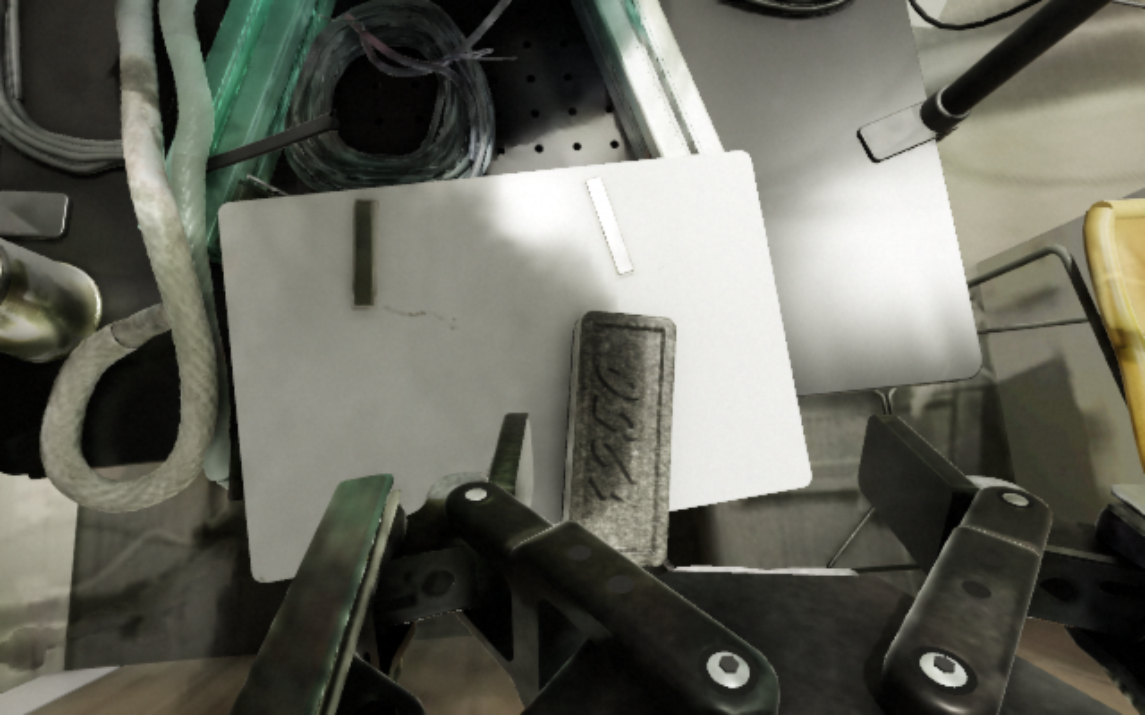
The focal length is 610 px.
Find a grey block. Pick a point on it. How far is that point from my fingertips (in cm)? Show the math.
Where the fingertips would meet: pixel (688, 422), depth ≈ 17.3 cm
Grey block: pixel (609, 413), depth ≈ 31.0 cm
Forward = object depth − fingertip depth = 31.0 − 17.3 = 13.7 cm
Right of the fingertips ≈ -1.4 cm
Down from the fingertips ≈ 1.0 cm
Total distance = √(forward² + right² + down²) = √(13.7² + (-1.4)² + 1.0²) = 13.8 cm
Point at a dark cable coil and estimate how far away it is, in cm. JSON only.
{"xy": [462, 84], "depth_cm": 37.5}
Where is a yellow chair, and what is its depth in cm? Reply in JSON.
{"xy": [1126, 269], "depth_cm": 66.3}
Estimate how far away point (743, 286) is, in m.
0.356
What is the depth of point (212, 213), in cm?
33.7
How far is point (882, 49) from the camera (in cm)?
46.0
